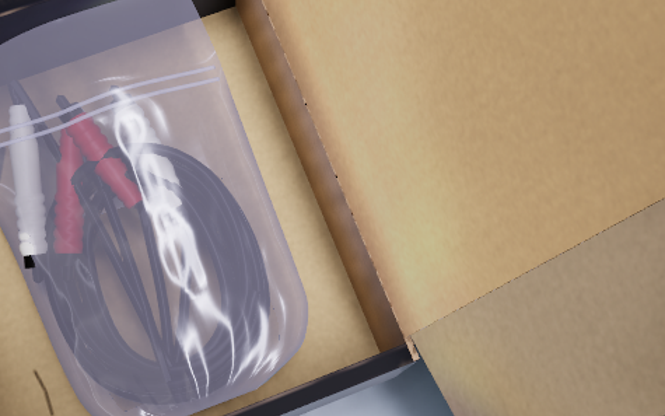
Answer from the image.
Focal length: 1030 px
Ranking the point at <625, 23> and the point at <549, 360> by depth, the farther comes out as the point at <549, 360>.
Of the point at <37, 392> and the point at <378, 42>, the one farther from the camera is the point at <37, 392>.
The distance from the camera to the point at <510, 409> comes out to 18.5 cm.
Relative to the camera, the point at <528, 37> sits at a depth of 16.4 cm.
